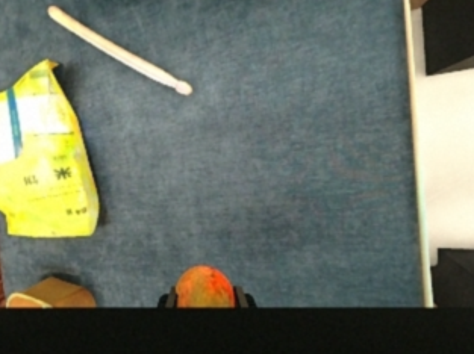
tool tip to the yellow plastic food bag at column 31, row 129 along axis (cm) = 10.9
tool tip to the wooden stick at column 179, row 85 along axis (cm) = 7.4
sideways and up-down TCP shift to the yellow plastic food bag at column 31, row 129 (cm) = left 22.0, up 15.2
